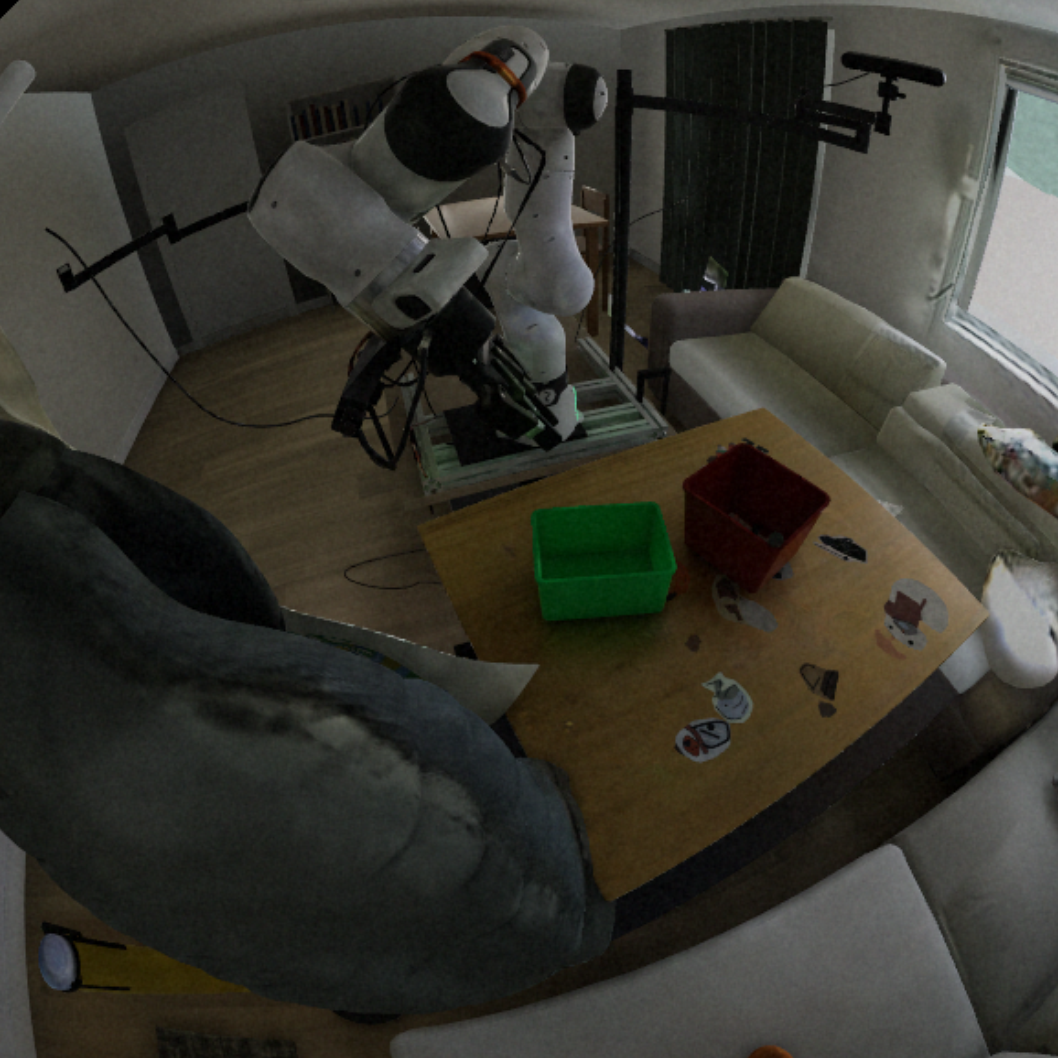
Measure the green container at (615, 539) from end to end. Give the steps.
Actual span ≈ 14.6 cm
Endpoints: (534, 565), (673, 555)
Span in pixels = √((673 − 534)² + (565 − 555)²) = 139 px
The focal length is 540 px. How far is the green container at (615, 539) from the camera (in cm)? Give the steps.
Distance from the camera = focal length × actual span ÷ span in pixels = 540 × 14.6 ÷ 139 = 56.7 cm
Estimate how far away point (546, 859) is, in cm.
32.8
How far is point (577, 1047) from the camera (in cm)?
64.6
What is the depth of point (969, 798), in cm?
83.7
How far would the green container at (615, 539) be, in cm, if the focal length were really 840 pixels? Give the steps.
Distance from the camera = focal length × actual span ÷ span in pixels = 840 × 14.6 ÷ 139 = 88.2 cm
